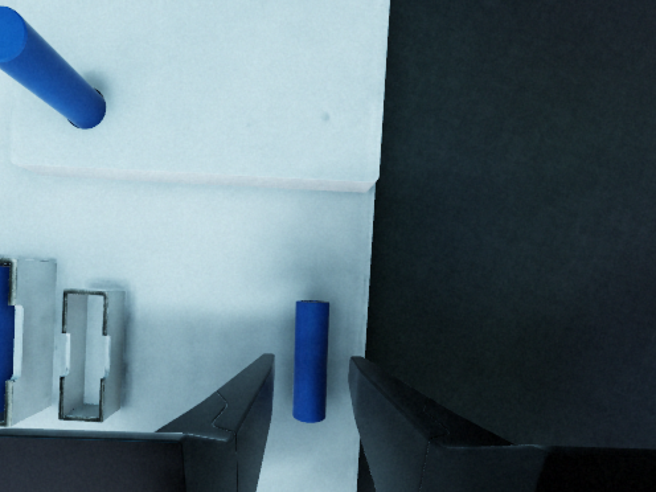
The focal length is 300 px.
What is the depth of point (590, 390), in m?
0.14
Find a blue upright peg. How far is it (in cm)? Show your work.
Location: (57, 90)
Edges: (21, 85), (56, 50)
Apparent span = sqrt((56 - 21)^2 + (85 - 50)^2) = 49 px
Actual span: about 1.6 cm
Distance from the camera = focal length * actual span / apparent span = 300 * 1.6 / 49 = 9.8 cm
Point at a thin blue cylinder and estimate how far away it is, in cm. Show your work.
Location: (315, 327)
Edges: (308, 422), (312, 300)
Apparent span = sqrt((312 - 308)^2 + (422 - 300)^2) = 122 px
Actual span: about 5.0 cm
Distance from the camera = focal length * actual span / apparent span = 300 * 5.0 / 122 = 12.3 cm
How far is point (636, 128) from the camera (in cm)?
13.9
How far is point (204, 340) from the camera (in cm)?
13.8
